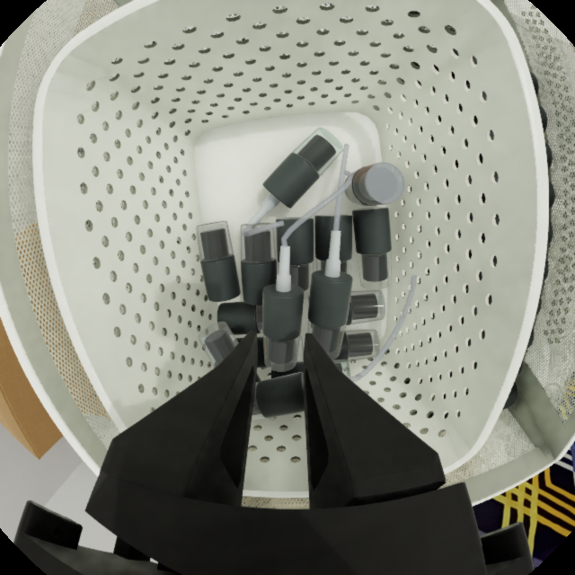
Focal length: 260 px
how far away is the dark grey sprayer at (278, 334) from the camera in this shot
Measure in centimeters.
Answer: Measured from the camera, the dark grey sprayer at (278, 334) is 12.2 centimetres away.
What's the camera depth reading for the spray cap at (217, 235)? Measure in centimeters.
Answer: The scene depth at the spray cap at (217, 235) is 13.0 centimetres.
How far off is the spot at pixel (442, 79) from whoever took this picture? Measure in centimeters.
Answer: The distance between the lens and the spot at pixel (442, 79) is 6.7 centimetres.
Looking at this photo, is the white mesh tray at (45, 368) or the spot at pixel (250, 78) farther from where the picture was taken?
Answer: Depth comparison of the white mesh tray at (45, 368) and the spot at pixel (250, 78): the farther is the spot at pixel (250, 78).
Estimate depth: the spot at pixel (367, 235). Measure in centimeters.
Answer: The camera is separated from the spot at pixel (367, 235) by 12.5 centimetres.
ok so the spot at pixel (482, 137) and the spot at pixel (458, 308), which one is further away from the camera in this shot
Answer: Between the spot at pixel (482, 137) and the spot at pixel (458, 308), the more distant from the lens is the spot at pixel (458, 308).
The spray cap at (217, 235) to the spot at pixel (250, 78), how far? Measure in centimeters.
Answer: In the real scene, the spray cap at (217, 235) and the spot at pixel (250, 78) are separated by 8.1 centimetres, point to point.
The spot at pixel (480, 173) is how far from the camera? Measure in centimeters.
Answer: The spot at pixel (480, 173) lies at roughly 6.9 centimetres from the camera.
